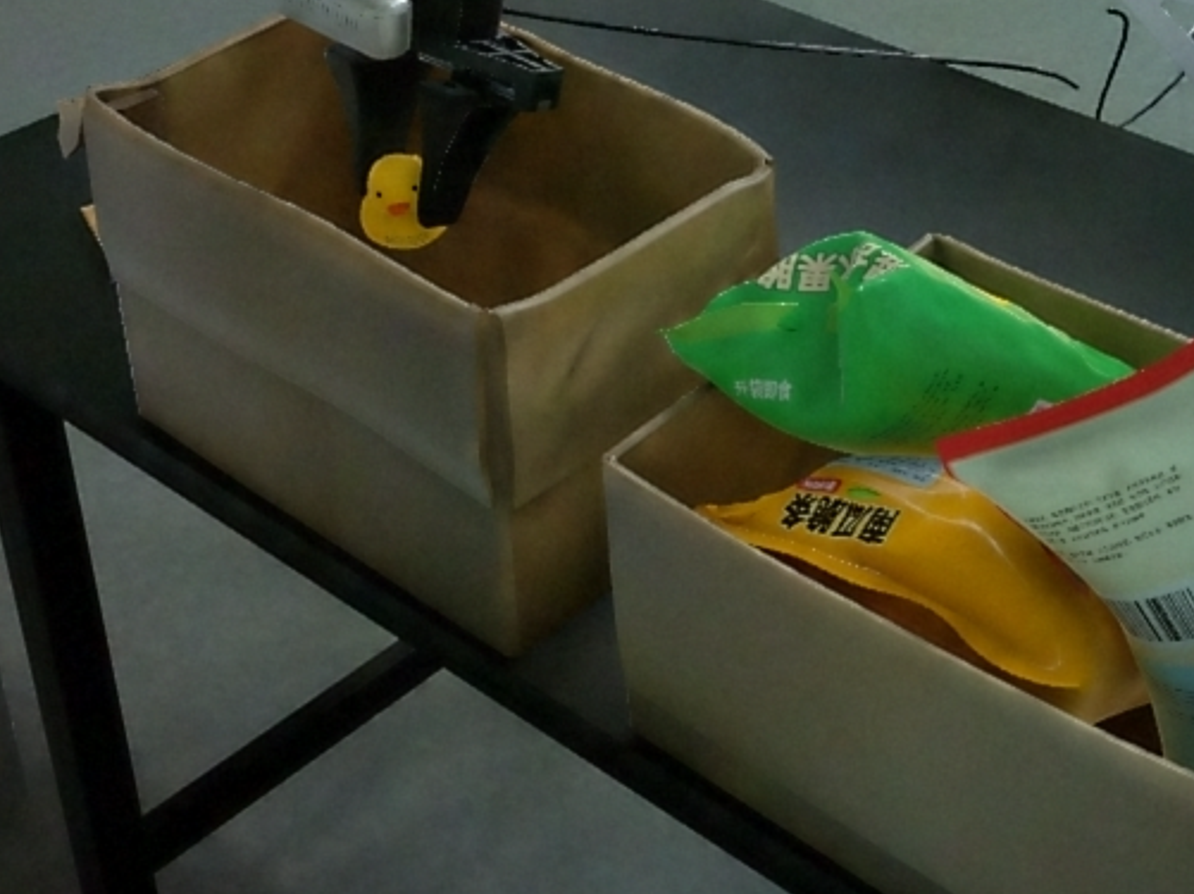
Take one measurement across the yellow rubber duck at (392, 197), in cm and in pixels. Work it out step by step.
Real size: about 4.4 cm
Edges: (379, 160), (411, 247)
Size in pixels = sqrt((411 - 379)^2 + (247 - 160)^2) = 93 px
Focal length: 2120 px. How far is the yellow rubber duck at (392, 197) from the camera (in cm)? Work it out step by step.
Distance from the camera = focal length * real size / size in pixels = 2120 * 4.4 / 93 = 100.3 cm
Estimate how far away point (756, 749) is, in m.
0.807
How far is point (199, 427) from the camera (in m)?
1.017
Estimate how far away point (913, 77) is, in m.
1.374
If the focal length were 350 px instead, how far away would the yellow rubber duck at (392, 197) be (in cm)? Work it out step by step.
Distance from the camera = focal length * real size / size in pixels = 350 * 4.4 / 93 = 16.6 cm
